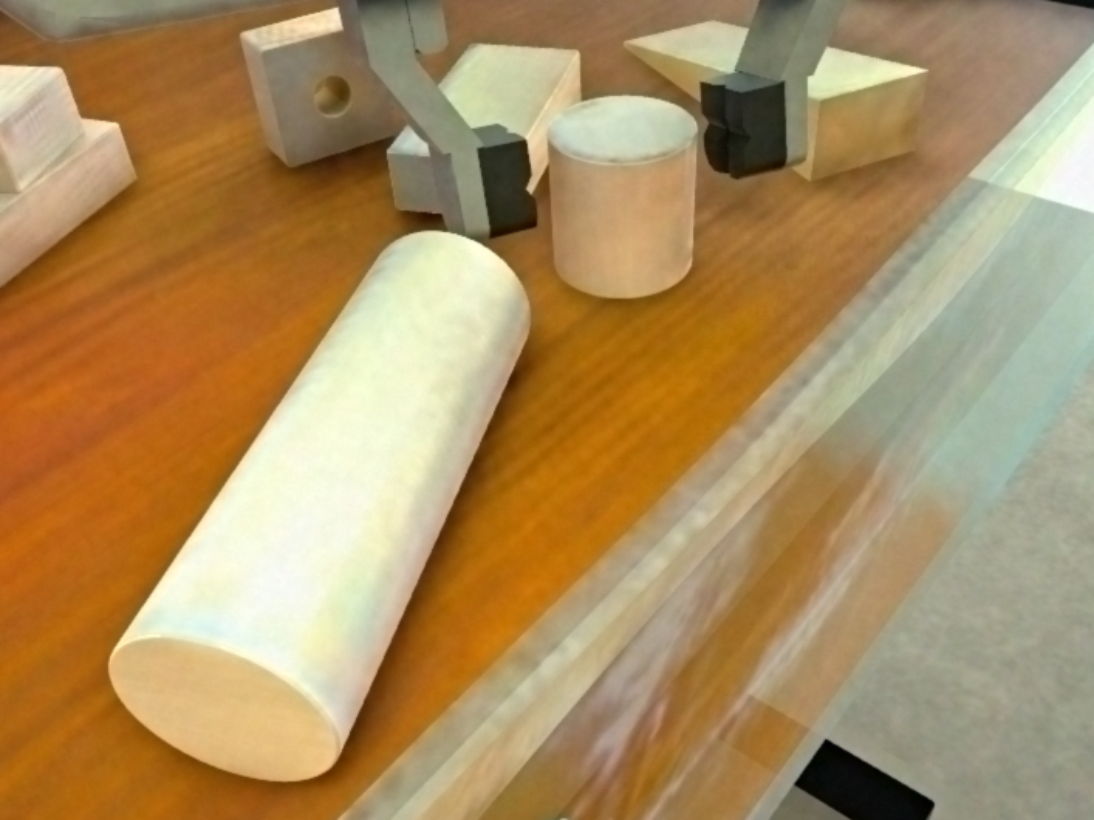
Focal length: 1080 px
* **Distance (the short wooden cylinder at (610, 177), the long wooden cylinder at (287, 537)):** 10 cm
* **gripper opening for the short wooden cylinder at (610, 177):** 3 cm
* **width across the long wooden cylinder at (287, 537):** 3 cm
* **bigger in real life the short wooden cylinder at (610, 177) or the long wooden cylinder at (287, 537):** The long wooden cylinder
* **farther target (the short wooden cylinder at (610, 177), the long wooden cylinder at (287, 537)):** The short wooden cylinder
